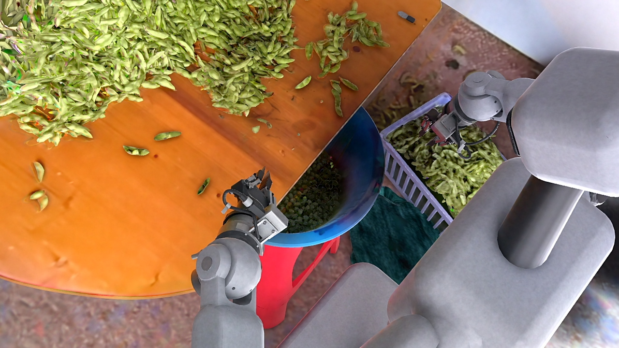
Measured from the camera, the green pods at pixel (331, 65) is 5.6 feet away.
In camera coordinates, pixel (487, 306) has a depth of 3.5 feet.
In this photo, of pixel (242, 89) and pixel (374, 220), the more distant one is pixel (374, 220).
Comparing pixel (135, 13) and pixel (412, 281), the smaller distance from the camera belongs to pixel (412, 281).
Pixel (277, 24) sits 5.6 feet from the camera.
